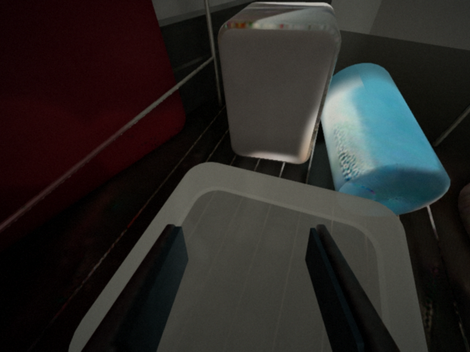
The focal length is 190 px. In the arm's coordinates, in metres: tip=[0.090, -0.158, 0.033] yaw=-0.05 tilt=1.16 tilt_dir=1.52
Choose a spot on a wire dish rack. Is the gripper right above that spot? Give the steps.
Wire dish rack: pixel (16, 216)
Spot straight below the gripper: (246, 254)
Offset right in the image ≈ -0.136 m
Offset up in the image ≈ 0.020 m
Image right, in the arm's axes = (cos(yaw), sin(yaw)) = (cos(-0.05), sin(-0.05)) = (0.999, -0.050)
Image up, in the arm's axes = (-sin(yaw), cos(yaw)) = (0.050, 0.999)
Move = offset right · image right + offset up · image up = -0.136 · (0.999, -0.050) + 0.020 · (0.050, 0.999) = (-0.135, 0.027) m
New position = tip + move = (0.090, -0.158) + (-0.135, 0.027) = (-0.045, -0.131) m
Length of the move = √((-0.135)² + 0.027²) = 0.138 m
Lined up (within 0.02 m)? 0.138 ≥ 0.02, so no
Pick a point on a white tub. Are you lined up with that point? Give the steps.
White tub: pixel (281, 71)
Spot straight below the gripper: (246, 254)
Offset right in the image ≈ 0.026 m
Offset up in the image ≈ 0.124 m
Image right, in the arm's axes = (cos(yaw), sin(yaw)) = (cos(-0.05), sin(-0.05)) = (0.999, -0.050)
Image up, in the arm's axes = (-sin(yaw), cos(yaw)) = (0.050, 0.999)
Move = offset right · image right + offset up · image up = 0.026 · (0.999, -0.050) + 0.124 · (0.050, 0.999) = (0.032, 0.123) m
New position = tip + move = (0.090, -0.158) + (0.032, 0.123) = (0.122, -0.035) m
Length of the move = √(0.032² + 0.123²) = 0.127 m
Lined up (within 0.02 m)? 0.127 ≥ 0.02, so no
